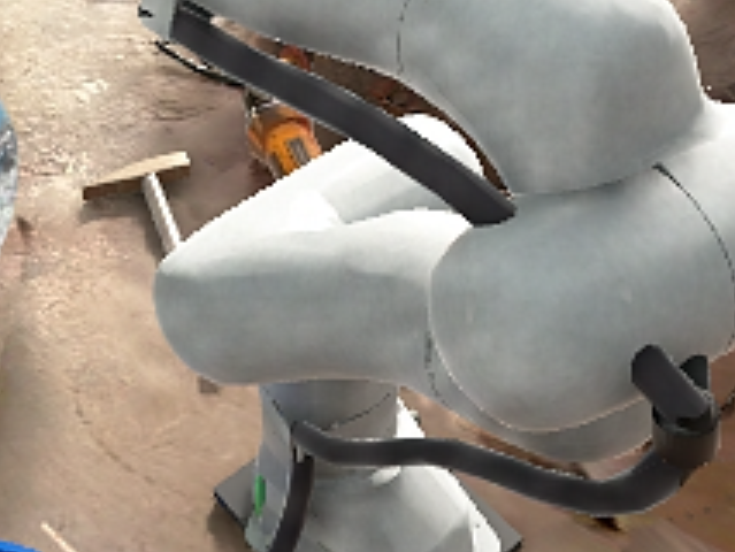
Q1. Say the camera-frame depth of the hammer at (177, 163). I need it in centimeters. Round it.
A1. 145

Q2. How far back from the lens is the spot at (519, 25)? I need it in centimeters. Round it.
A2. 63

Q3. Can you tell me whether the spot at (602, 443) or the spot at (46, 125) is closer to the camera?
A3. spot at (602, 443)

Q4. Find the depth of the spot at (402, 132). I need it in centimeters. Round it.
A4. 66

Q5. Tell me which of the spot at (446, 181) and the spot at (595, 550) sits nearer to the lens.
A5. spot at (446, 181)

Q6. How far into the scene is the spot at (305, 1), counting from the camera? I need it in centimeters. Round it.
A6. 70

